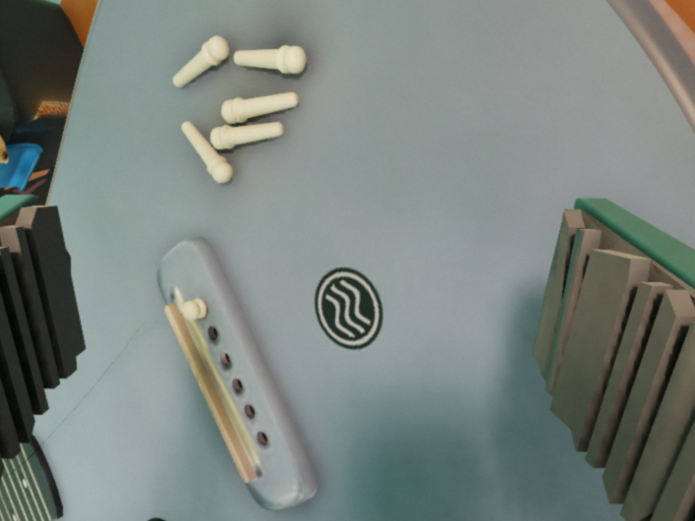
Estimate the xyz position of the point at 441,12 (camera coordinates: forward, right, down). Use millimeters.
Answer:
(147, 22, -60)

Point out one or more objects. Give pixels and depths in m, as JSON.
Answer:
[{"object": "loose bridge pin", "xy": [247, 109], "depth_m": 0.182}]

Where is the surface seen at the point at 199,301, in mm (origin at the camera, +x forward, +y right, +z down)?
(207, -56, 15)

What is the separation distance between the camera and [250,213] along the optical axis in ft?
0.644

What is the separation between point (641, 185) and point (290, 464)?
13.7 cm

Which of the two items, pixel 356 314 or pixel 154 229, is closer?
pixel 356 314

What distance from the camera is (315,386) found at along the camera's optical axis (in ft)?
0.626

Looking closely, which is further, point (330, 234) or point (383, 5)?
point (330, 234)

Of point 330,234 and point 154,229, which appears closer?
point 330,234

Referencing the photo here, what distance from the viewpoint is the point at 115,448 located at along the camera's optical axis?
282 mm

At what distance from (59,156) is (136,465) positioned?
0.511ft

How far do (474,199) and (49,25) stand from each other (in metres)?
0.363

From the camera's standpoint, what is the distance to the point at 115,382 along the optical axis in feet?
0.887

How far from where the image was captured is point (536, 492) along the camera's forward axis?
5.89 inches

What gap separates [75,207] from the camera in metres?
0.265

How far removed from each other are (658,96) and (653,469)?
0.092 metres

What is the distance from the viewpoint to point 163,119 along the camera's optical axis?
0.708 feet

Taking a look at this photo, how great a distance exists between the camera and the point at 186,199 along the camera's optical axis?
0.215 m
